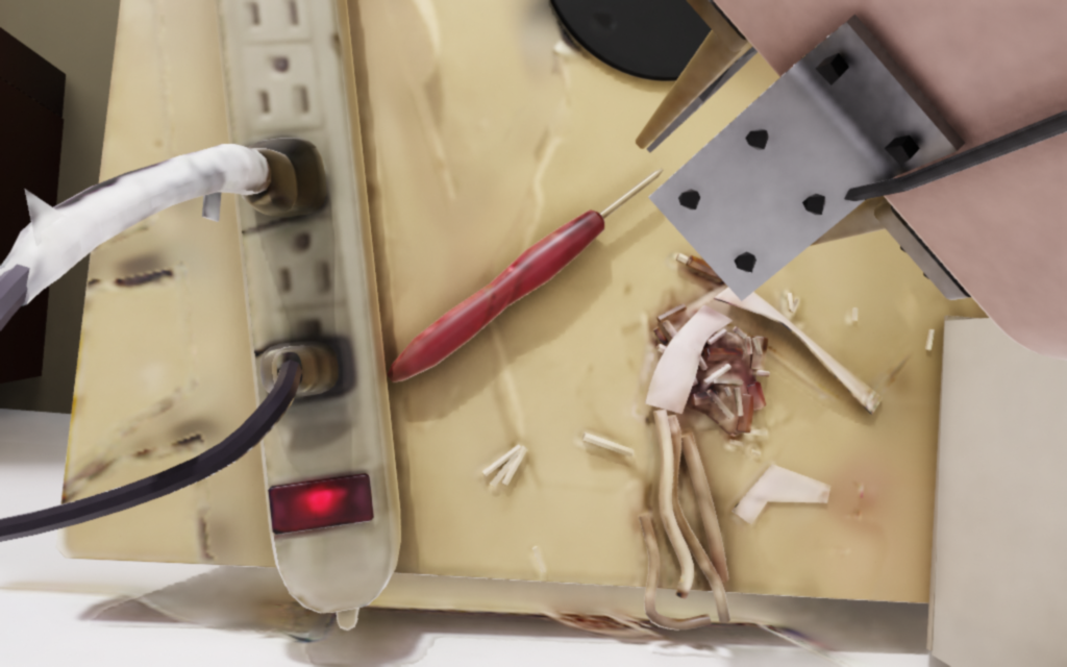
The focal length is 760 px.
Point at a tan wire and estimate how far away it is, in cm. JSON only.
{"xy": [667, 430], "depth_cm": 32.0}
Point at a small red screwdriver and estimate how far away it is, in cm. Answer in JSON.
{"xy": [458, 327], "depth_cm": 29.8}
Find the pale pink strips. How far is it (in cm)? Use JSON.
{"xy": [684, 363], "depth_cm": 32.1}
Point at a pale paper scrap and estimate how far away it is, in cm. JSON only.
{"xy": [800, 487], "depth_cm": 33.7}
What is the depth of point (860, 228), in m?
0.185
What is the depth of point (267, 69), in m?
0.268
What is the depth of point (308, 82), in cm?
27.1
